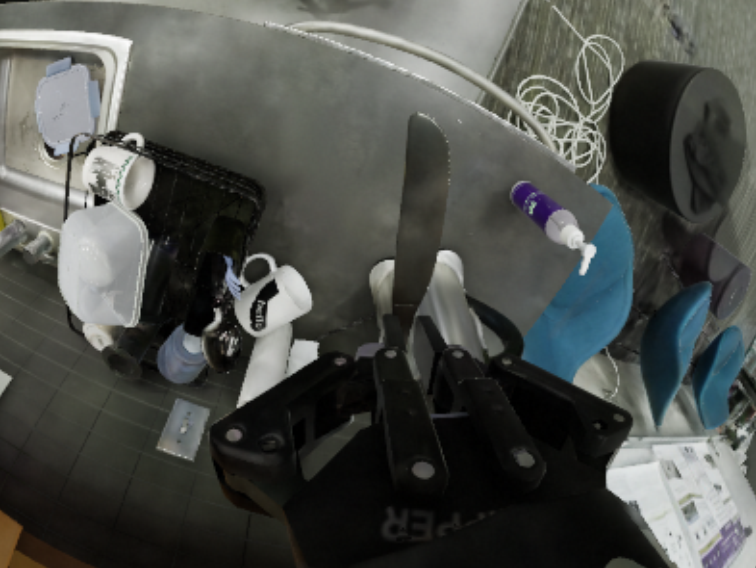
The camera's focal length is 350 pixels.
1. For this image, determine the depth of the clear plastic container at (108, 280). Answer in cm. A rough figure will do. Return JSON.
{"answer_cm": 39}
2. my fingertips and the white mug at (258, 312), less than 22 centimetres apart? Return JSON.
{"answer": false}
3. Operator check: the clear plastic container at (108, 280) left or right of TCP? Return JSON.
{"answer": "left"}
